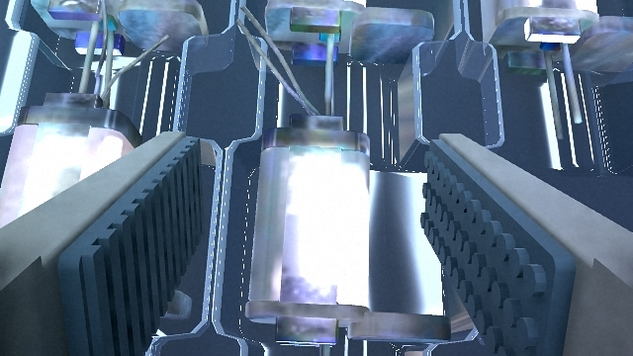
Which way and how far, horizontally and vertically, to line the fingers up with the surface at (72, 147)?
Left: 5 centimeters / up: 0 centimeters

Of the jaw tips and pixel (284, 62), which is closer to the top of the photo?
Pixel (284, 62)

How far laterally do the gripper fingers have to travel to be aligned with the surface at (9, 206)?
Left: 6 centimeters

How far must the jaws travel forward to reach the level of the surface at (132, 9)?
Around 4 centimeters

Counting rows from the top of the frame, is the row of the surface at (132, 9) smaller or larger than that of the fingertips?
Smaller

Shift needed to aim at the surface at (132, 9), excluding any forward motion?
Left: 4 centimeters / up: 3 centimeters

